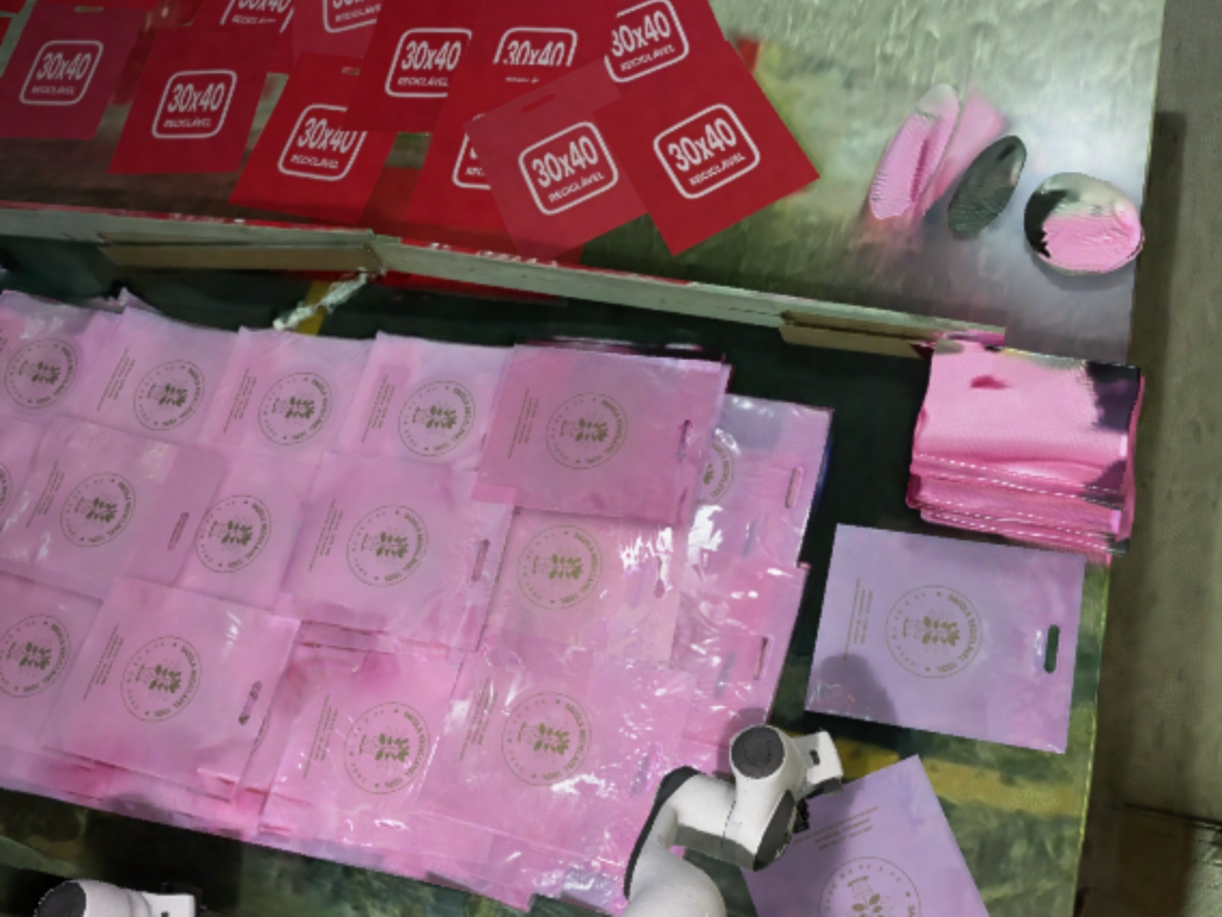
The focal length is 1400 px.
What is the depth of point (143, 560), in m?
2.65
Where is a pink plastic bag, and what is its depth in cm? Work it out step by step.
Pixel: (599, 440)
Edges: (493, 420), (703, 443)
Apparent size = sqrt((703 - 493)^2 + (443 - 420)^2) = 211 px
Physical size ≈ 40.7 cm
Depth = focal length * physical size / apparent size = 1400 * 40.7 / 211 = 270.0 cm
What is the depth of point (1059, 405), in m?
2.28
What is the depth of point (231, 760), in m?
2.43
